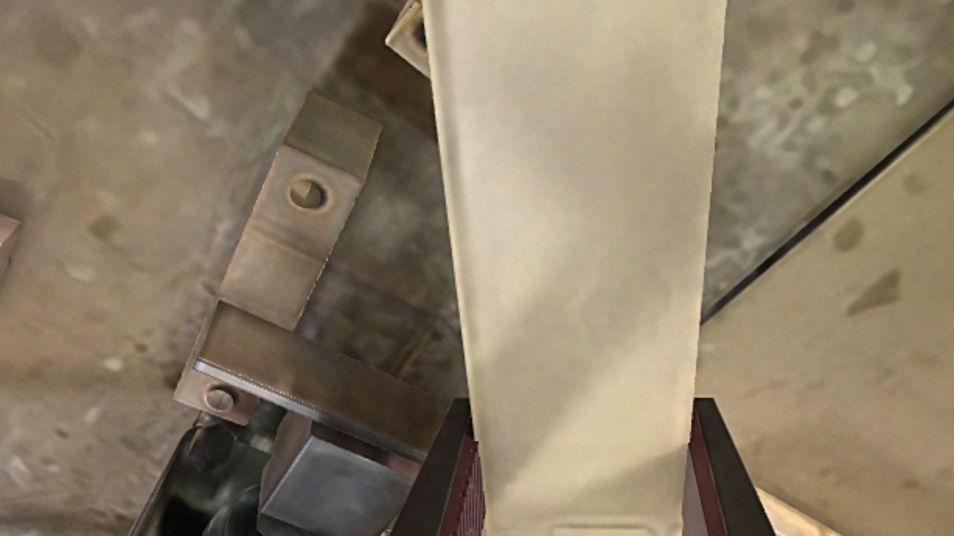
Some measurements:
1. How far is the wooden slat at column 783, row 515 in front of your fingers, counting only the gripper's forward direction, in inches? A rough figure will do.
The wooden slat at column 783, row 515: 5 inches.
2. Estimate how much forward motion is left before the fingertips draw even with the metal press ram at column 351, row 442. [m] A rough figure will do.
Roughly 0.06 metres ahead of the tips.
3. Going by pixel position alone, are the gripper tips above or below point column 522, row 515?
The gripper tips appear above point column 522, row 515 in the frame.
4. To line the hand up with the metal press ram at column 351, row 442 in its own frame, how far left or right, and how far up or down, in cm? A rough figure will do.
It's 7 centimetres to the left and 3 centimetres down.
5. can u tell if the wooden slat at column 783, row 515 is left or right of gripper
right
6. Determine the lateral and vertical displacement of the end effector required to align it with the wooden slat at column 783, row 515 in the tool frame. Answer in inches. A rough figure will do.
To line the gripper up with the wooden slat at column 783, row 515 in its own frame, it should move 3 inches to the right and 4 inches down.
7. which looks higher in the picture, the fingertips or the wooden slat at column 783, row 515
The fingertips are higher in the picture.
